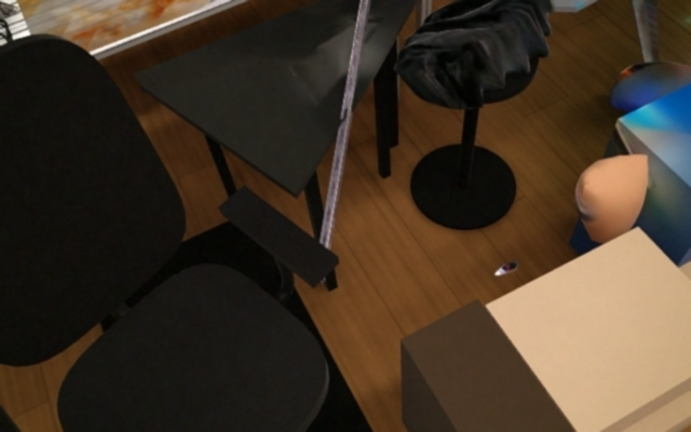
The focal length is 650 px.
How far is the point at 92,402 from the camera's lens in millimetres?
1300

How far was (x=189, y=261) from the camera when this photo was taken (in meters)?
2.030

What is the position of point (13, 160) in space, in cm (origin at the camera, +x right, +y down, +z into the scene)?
(-52.5, -8.8, 102.5)

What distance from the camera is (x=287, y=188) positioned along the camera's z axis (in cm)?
136.4

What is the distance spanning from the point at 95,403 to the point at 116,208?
405 millimetres

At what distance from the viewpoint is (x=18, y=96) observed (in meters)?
0.987

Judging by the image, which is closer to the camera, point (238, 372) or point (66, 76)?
point (66, 76)

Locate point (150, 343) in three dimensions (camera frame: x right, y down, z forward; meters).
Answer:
(-0.410, 0.269, 1.361)

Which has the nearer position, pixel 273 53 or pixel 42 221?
pixel 42 221

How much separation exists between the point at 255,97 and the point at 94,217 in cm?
50.3

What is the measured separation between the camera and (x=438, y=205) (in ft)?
6.739

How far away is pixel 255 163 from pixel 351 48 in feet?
1.337

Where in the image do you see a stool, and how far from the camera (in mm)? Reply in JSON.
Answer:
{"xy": [448, 185], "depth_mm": 2096}

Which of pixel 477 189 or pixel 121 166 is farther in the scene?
pixel 477 189

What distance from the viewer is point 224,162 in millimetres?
1847

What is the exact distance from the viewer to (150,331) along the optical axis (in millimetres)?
1378

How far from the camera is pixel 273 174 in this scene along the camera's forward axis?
1387 millimetres

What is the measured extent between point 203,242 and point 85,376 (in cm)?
77.9
